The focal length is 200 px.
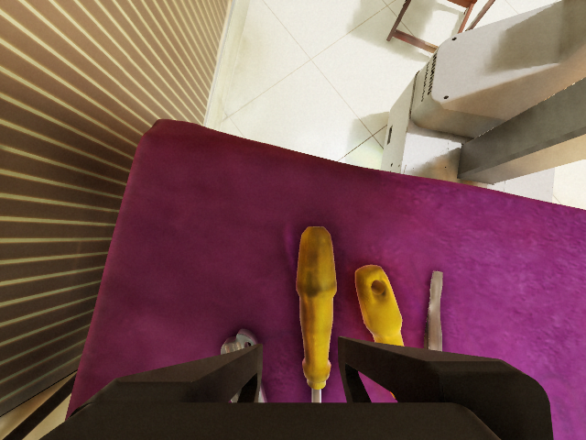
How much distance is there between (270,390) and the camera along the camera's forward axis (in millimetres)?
140

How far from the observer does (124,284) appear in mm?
147

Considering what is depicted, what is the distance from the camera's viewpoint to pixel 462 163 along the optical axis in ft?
2.152

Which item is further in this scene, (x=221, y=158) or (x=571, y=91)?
(x=571, y=91)

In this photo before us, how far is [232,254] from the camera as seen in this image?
0.487ft

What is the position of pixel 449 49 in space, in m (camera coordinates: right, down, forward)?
(0.450, -0.493, 0.581)

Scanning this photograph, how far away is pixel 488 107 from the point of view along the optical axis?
1.831ft

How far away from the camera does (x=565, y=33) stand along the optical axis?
17.73 inches

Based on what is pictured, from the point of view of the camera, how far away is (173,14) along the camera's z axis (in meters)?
0.563

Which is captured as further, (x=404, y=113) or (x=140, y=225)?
(x=404, y=113)

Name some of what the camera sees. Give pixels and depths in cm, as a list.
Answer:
- stool (422, 46): 92.4 cm
- tweezers (431, 337): 13.6 cm
- long yellow screwdriver (321, 294): 11.9 cm

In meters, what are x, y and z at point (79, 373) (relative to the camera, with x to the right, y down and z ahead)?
(-0.152, 0.109, 0.144)

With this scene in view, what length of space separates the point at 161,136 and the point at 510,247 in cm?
27.7

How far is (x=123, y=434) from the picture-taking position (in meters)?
0.030

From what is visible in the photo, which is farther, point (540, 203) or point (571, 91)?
point (571, 91)

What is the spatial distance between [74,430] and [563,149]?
0.757 meters

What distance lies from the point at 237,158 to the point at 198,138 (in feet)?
0.133

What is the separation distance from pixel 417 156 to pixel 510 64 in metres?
0.274
